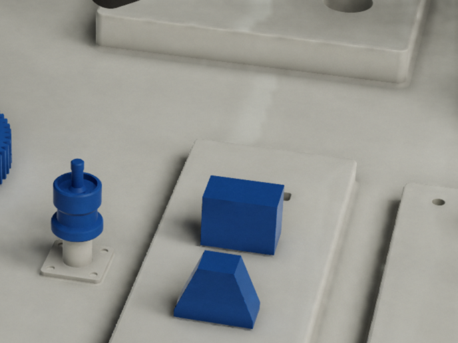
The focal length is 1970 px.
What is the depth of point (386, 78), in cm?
65.1
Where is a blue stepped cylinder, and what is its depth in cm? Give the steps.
Location: (69, 225)
Edges: (77, 158), (77, 241)
Size in the image = 241 − 158 = 83 px
Real size ≈ 2.3 cm
Depth = focal length × real size / size in the image = 1970 × 2.3 / 83 = 54.6 cm
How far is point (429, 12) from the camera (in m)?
0.699
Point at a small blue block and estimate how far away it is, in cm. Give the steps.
Location: (210, 291)
Edges: (185, 282), (256, 293)
Size in the image = √((256 − 185)² + (293 − 282)²) = 72 px
Real size ≈ 1.9 cm
Depth = focal length × real size / size in the image = 1970 × 1.9 / 72 = 52.0 cm
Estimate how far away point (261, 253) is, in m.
0.549
